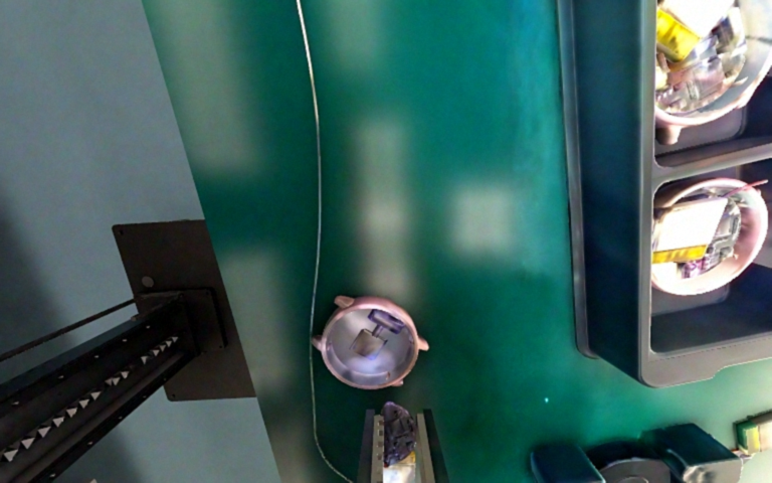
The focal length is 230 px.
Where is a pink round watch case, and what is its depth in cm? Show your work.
Position in the image: (355, 345)
Edge pixels: (331, 314), (409, 371)
Size in pixels = sqrt((409 - 331)^2 + (371 - 314)^2) = 97 px
Physical size: about 4.3 cm
Distance from the camera = focal length * physical size / size in pixels = 230 * 4.3 / 97 = 10.2 cm
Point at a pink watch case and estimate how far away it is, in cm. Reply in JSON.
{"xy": [701, 231], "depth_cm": 8.2}
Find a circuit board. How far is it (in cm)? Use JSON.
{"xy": [395, 435], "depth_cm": 9.6}
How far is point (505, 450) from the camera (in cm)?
12.4
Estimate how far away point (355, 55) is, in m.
0.08
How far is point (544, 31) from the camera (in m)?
0.08
